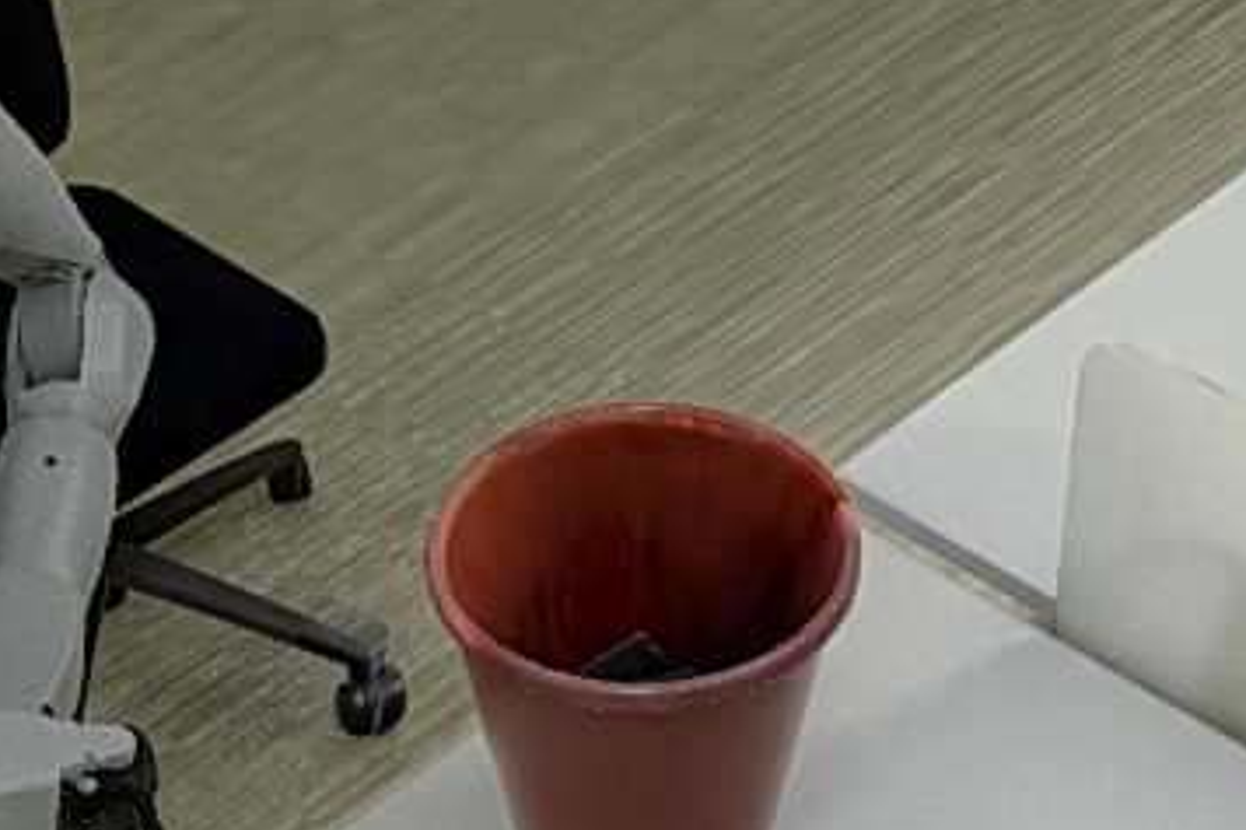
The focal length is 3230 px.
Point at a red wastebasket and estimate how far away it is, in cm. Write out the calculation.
Position in the image: (736, 593)
Opposite edges: (427, 583), (808, 712)
Size in pixels = sqrt((808 - 427)^2 + (712 - 583)^2) = 402 px
True size: about 28.7 cm
Depth = focal length * true size / size in pixels = 3230 * 28.7 / 402 = 230.6 cm
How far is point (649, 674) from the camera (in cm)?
248.1
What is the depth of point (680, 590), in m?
2.459
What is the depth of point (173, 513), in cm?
374.2
